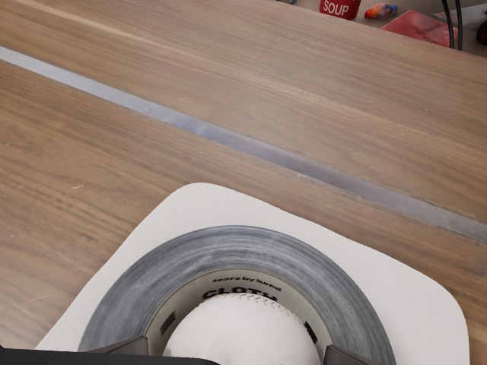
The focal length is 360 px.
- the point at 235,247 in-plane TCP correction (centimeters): left by 0.2; up by 1.6
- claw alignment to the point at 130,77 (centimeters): left by 11.9; up by 6.2
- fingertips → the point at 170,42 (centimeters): 36.5
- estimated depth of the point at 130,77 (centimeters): 37.7
